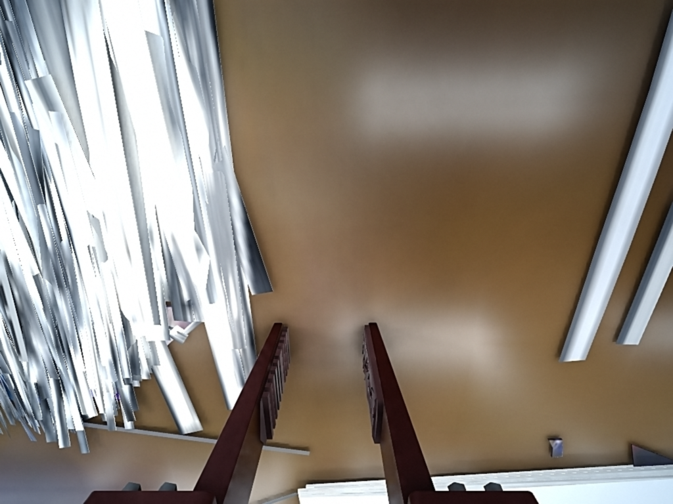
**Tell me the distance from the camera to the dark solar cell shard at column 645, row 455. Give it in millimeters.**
Approx. 156 millimeters.

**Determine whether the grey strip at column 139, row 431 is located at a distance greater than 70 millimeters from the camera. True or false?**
True.

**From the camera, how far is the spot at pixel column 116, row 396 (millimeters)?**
Approx. 141 millimeters.

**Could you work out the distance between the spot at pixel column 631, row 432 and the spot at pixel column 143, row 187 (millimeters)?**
Approx. 281 millimeters.

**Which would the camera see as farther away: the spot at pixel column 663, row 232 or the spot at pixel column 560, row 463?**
The spot at pixel column 560, row 463.

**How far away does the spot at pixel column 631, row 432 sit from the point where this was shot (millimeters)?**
Approx. 154 millimeters.

